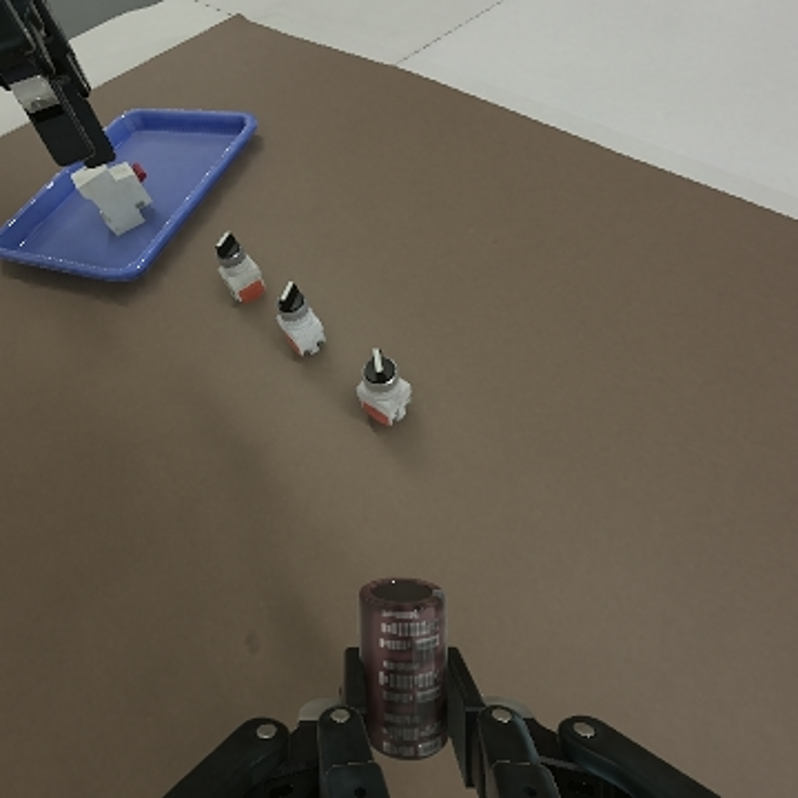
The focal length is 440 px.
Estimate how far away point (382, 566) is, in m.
0.322
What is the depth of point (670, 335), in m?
0.378
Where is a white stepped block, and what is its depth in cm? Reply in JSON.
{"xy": [118, 209], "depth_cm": 56.2}
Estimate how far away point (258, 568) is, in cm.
33.6
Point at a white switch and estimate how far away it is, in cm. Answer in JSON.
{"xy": [384, 382], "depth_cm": 33.0}
